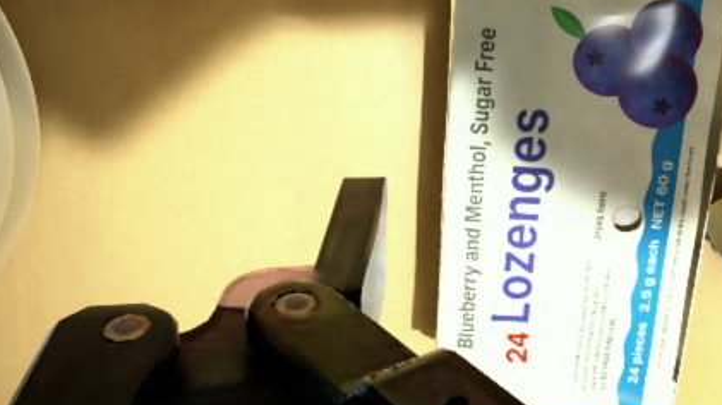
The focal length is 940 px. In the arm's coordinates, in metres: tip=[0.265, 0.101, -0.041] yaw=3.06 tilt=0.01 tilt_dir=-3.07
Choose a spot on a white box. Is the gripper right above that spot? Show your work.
White box: at (613, 71)
Going straight down, the gripper lands at: (591, 104)
Offset right in the picture: about 0.004 m
Offset up in the picture: about 0.008 m
Picture right, in the arm's axes = (cos(yaw), sin(yaw)) = (cos(3.06), sin(3.06)) = (-0.997, 0.082)
Picture up, in the arm's axes = (-sin(yaw), cos(yaw)) = (-0.082, -0.997)
Move = offset right * picture right + offset up * picture up = 0.004 * (-0.997, 0.082) + 0.008 * (-0.082, -0.997) = (-0.005, -0.008) m
Goal = tip + move = (0.265, 0.101) + (-0.005, -0.008) = (0.260, 0.093) m
Length of the move = sqrt((-0.005)^2 + (-0.008)^2) = 0.009 m
Lined up (within 0.02 m)? 0.009 < 0.02, so yes
